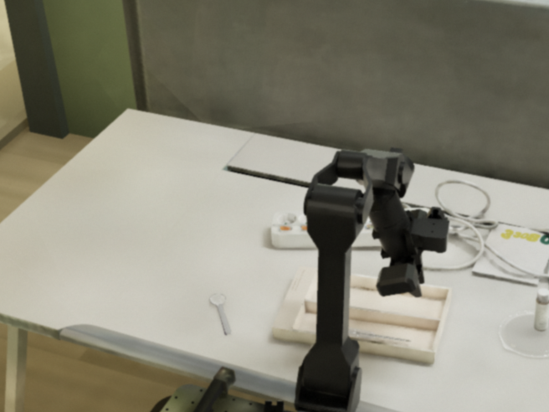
### Camera distance of the clear plastic lid seen at 518,338 (m)? No need to be exact. Answer in JSON.
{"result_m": 2.0}

### What's the distance from my viewpoint to pixel 49,384 (m)? No need to be exact. Answer in JSON.
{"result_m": 3.1}

### Tell me the distance between the light grey cable seen at 485,223 and the clear plastic lid seen at 518,338. I need it in m. No need to be exact. Answer in JSON.
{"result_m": 0.3}

